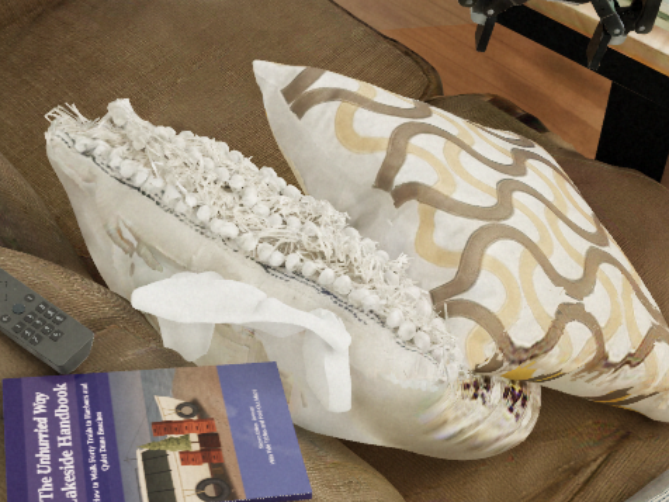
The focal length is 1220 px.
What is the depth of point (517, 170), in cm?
135.8
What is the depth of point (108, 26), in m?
1.773
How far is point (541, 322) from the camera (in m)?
1.195
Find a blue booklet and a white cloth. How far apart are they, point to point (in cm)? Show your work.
Blue booklet: at (124, 454), depth ≈ 96.1 cm
White cloth: at (169, 300), depth ≈ 103.5 cm
Gap in the image plane ≈ 12.2 cm
Depth gap = 103.5 − 96.1 = 7.4 cm
Straight-line distance = √(gap in the image plane² + depth gap²) = √(12.2² + 7.4²) = 14.3 cm
